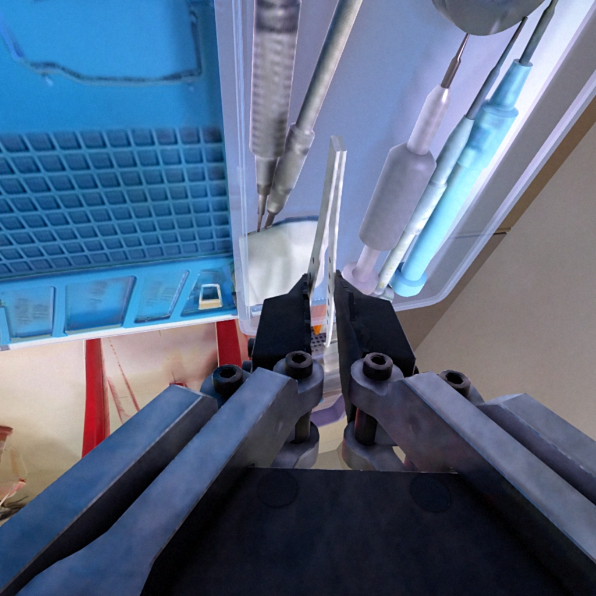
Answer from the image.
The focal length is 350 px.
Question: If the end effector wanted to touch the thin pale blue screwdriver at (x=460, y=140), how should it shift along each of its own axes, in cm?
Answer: Right: 4.9 centimetres, then up: 4.6 centimetres, then forward: 1.4 centimetres

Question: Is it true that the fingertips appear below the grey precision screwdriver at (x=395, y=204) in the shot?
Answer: Yes

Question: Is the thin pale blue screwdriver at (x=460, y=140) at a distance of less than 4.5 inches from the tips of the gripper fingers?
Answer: Yes

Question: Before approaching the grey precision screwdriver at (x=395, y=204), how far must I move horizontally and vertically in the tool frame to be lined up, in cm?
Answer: Right: 2.9 centimetres, then up: 2.4 centimetres

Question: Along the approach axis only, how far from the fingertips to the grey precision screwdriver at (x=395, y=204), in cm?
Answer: 1.5 centimetres

